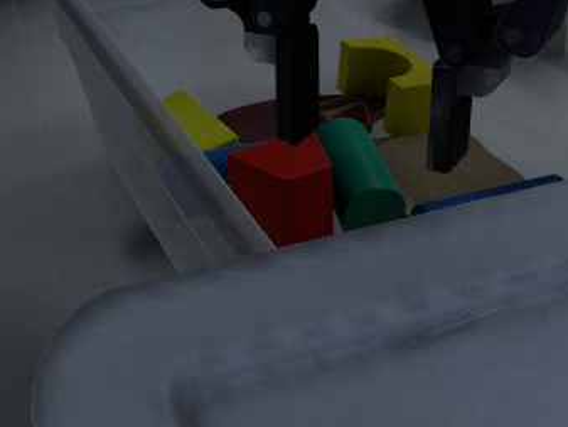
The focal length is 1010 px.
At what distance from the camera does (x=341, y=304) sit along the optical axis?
19.8 cm

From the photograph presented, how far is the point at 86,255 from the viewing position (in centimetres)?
43.5

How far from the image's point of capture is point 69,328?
18.9cm

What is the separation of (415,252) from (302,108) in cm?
14.8

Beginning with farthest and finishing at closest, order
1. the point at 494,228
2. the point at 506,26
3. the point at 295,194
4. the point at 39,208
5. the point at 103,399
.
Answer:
the point at 39,208 > the point at 295,194 > the point at 506,26 > the point at 494,228 > the point at 103,399

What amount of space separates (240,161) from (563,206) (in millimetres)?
207

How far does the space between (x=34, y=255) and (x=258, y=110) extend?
0.14 meters

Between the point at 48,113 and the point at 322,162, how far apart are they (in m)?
0.20

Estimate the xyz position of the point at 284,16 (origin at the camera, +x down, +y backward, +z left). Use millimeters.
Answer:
(-63, -322, 0)

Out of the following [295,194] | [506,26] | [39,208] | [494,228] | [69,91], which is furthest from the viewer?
[69,91]

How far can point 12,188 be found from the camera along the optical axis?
19.03 inches

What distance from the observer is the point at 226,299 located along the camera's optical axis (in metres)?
0.20

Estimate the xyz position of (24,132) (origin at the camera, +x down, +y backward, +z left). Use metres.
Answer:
(-0.042, -0.529, 0.134)

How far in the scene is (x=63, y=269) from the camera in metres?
0.43

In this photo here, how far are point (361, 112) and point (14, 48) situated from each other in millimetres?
237

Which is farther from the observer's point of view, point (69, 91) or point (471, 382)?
point (69, 91)

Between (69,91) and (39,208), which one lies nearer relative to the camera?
(39,208)

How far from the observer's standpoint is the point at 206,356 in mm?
190

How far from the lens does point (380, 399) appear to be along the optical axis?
19.8cm

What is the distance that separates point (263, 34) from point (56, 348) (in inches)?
6.77

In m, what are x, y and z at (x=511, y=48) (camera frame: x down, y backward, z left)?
(-0.048, -0.290, -0.066)

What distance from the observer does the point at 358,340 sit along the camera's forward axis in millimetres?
200

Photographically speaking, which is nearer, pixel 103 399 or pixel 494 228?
pixel 103 399
